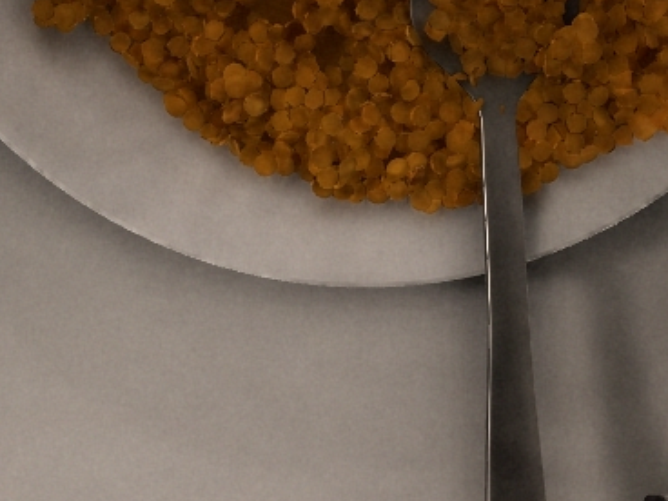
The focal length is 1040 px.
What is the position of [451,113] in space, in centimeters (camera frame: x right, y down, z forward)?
(2.2, -2.5, 19.3)

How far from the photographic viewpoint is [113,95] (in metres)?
0.194

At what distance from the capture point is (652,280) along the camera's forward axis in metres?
0.216

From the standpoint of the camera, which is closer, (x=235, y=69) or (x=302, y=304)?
(x=235, y=69)

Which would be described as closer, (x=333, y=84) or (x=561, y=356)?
(x=333, y=84)

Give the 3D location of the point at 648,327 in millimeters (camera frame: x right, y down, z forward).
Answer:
(65, 16, 218)

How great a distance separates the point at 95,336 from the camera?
0.211 meters

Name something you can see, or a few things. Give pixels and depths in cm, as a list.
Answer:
- metal spoon (512, 367): 19.0 cm

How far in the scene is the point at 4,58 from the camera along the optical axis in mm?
187

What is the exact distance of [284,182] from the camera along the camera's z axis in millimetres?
198

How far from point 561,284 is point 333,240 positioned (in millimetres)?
52

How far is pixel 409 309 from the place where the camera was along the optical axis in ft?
0.703

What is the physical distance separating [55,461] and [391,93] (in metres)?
0.103

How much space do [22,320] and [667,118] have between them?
0.131 meters

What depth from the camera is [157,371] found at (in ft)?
0.700

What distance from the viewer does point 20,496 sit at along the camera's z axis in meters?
0.216

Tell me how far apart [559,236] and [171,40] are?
0.081 m
